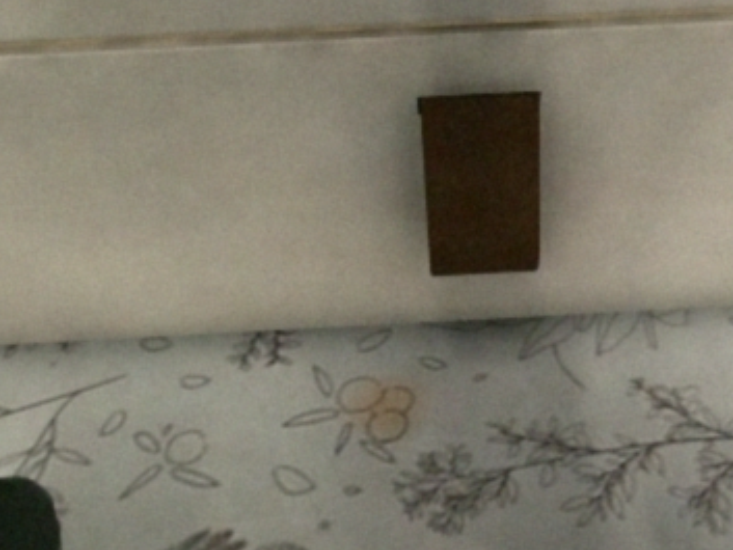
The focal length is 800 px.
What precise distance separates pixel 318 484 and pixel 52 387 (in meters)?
0.066

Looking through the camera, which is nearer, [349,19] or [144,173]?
[349,19]

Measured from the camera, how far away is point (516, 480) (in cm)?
15.8

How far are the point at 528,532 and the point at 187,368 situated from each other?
0.271 ft

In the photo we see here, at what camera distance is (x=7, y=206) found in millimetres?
159

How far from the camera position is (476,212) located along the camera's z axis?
0.464 feet

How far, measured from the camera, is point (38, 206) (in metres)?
0.159

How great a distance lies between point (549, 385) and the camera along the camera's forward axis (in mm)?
171

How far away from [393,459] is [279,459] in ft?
0.076

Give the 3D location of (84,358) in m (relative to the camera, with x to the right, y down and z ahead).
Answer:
(-0.063, 0.018, 0.190)

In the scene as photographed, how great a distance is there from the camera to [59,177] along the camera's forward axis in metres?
0.153

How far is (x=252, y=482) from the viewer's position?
165 millimetres

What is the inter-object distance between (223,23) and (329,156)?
0.101 ft

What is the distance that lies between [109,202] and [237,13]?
50mm

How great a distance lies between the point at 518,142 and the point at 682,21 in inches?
1.30

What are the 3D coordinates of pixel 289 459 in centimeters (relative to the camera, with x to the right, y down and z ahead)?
(-1.5, 3.7, 16.7)

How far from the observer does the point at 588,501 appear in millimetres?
153

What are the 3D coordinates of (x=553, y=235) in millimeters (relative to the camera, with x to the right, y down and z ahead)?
(39, -8, 161)

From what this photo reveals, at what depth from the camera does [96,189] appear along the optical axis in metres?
0.155
